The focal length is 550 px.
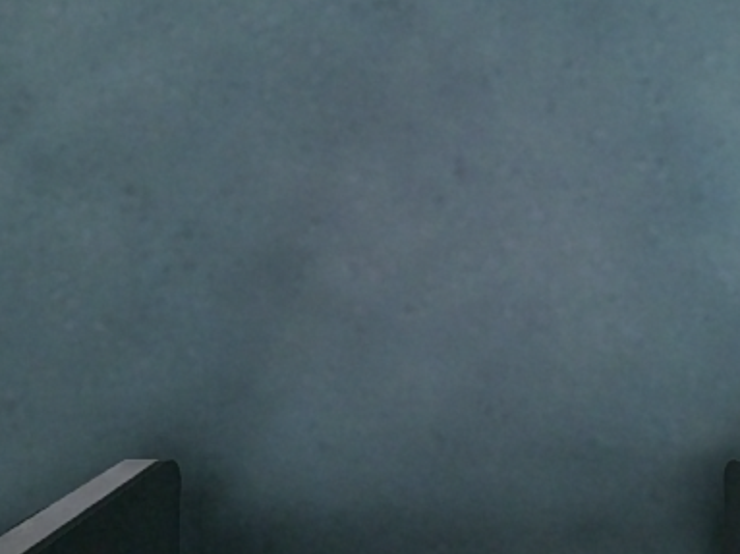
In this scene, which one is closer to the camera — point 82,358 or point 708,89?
point 708,89

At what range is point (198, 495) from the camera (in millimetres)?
101

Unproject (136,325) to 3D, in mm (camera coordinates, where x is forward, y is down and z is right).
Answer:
(102, 7, -38)

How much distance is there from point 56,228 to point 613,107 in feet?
0.319

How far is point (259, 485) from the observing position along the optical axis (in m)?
0.099

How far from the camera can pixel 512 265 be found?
0.089m

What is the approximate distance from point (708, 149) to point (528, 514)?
0.068 metres

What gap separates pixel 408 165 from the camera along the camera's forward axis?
91 millimetres

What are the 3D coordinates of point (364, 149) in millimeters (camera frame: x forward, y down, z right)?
(93, -22, 0)

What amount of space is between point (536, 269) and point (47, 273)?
0.083m

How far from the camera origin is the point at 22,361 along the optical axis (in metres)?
0.106

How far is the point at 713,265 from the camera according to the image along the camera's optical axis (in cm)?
8.3

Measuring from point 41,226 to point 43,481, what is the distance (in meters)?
0.043

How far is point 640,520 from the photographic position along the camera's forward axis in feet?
0.288

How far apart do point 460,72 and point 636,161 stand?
0.110 ft

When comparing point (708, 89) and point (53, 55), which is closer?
point (708, 89)

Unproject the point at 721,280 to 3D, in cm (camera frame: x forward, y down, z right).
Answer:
(8.3, 0.1, 5.9)

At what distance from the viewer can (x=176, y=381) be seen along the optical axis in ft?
0.331

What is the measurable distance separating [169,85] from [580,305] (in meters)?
0.080

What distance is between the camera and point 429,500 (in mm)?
94
